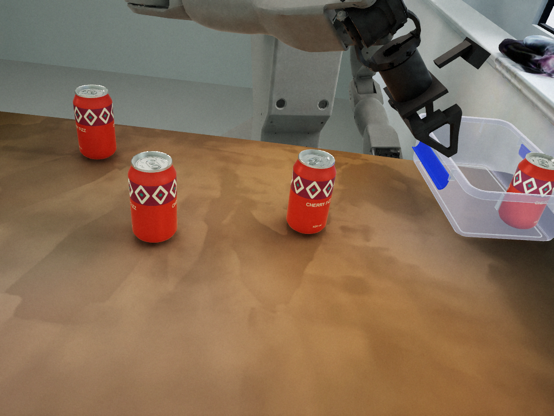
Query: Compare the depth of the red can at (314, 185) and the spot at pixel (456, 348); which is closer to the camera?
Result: the spot at pixel (456, 348)
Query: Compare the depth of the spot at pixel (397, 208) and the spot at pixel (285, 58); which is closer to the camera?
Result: the spot at pixel (397, 208)
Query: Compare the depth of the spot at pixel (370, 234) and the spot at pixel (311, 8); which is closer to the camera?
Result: the spot at pixel (311, 8)
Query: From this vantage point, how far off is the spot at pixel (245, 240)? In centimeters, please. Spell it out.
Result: seventy-two centimetres
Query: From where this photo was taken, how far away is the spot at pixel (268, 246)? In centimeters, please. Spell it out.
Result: seventy-one centimetres
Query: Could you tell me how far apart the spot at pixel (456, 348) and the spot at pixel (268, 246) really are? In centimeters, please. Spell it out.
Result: twenty-nine centimetres
